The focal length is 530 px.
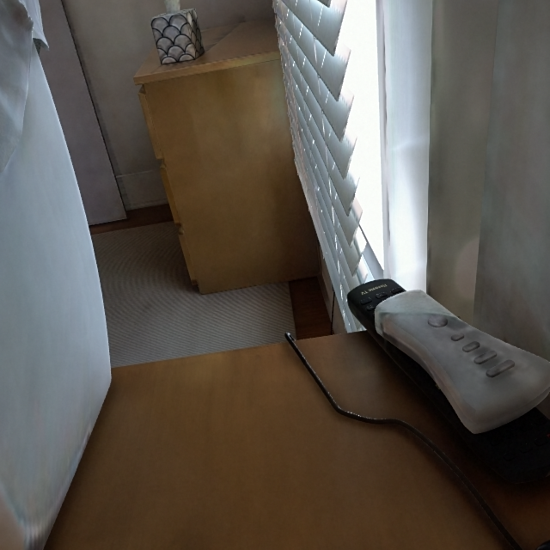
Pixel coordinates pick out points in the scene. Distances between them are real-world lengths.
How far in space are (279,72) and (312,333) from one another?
77.8cm

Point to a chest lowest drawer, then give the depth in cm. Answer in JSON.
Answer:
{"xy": [190, 270], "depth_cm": 184.2}

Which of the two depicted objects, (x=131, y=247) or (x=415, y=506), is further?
(x=131, y=247)

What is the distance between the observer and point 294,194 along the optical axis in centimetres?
172.8

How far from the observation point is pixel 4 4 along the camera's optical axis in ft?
0.909

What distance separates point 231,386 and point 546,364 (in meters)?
0.227

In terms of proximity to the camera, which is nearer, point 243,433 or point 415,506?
point 415,506

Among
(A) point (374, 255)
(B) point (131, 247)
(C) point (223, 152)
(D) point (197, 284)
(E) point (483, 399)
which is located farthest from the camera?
(B) point (131, 247)

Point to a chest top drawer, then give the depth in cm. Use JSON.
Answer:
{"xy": [145, 109], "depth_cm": 154.9}

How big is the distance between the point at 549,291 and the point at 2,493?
1.189ft

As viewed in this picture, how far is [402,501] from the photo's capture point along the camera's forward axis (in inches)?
12.76

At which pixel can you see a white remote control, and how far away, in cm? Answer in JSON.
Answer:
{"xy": [498, 394], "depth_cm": 32.0}

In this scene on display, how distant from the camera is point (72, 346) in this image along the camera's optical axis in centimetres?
34.9

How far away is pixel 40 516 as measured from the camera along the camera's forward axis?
12.46 inches

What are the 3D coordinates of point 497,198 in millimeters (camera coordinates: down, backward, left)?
(-62, -433, -181)

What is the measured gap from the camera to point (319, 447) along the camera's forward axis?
36.6 centimetres

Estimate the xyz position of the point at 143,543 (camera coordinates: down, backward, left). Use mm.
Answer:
(164, -325, 80)

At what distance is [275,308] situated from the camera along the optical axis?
177.0 cm

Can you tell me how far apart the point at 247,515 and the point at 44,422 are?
13.5 centimetres

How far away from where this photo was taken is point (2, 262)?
0.877ft
